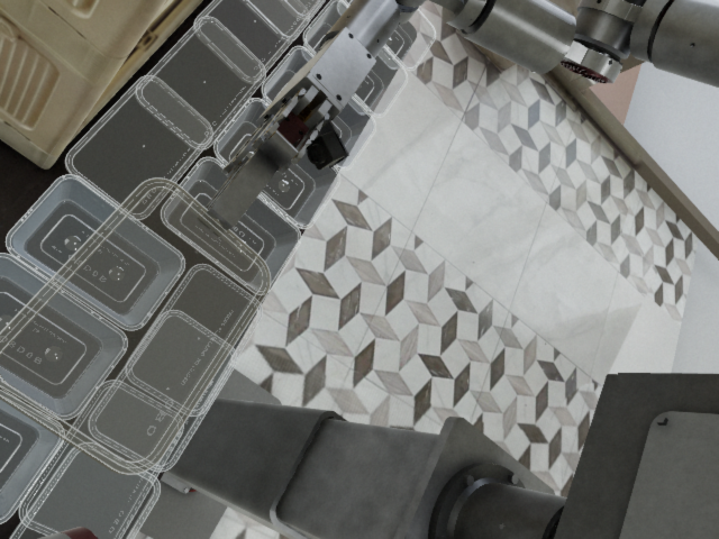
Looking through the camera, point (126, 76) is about 751 mm away.
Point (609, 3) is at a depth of 664 mm.
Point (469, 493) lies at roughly 576 mm from the camera.
